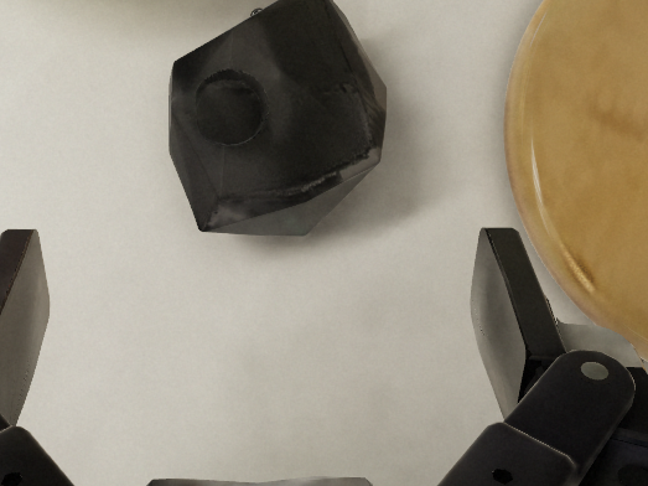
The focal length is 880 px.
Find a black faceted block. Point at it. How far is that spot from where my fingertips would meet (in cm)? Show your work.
Where the fingertips would meet: pixel (262, 231), depth ≈ 18.8 cm
Black faceted block: pixel (311, 109), depth ≈ 24.6 cm
Forward = object depth - fingertip depth = 24.6 - 18.8 = 5.8 cm
Right of the fingertips ≈ 1.3 cm
Down from the fingertips ≈ -3.0 cm
Total distance = sqrt(forward^2 + right^2 + down^2) = sqrt(5.8^2 + 1.3^2 + (-3.0)^2) = 6.7 cm
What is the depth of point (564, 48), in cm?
29.1
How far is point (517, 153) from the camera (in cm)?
28.7
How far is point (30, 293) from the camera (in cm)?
16.4
